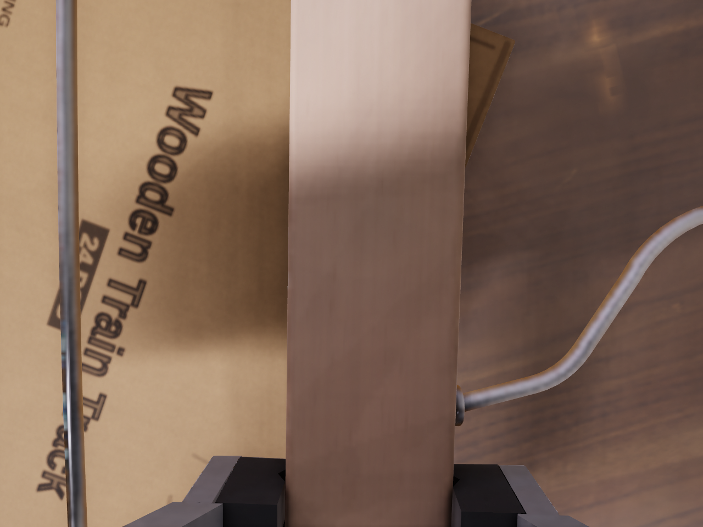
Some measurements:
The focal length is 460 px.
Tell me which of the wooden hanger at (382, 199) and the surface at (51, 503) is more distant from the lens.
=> the surface at (51, 503)
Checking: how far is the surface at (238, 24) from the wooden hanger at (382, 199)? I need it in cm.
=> 8 cm
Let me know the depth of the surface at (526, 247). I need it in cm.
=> 19 cm
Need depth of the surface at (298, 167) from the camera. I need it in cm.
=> 7 cm
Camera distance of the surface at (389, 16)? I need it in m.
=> 0.07 m
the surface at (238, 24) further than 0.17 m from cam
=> nope
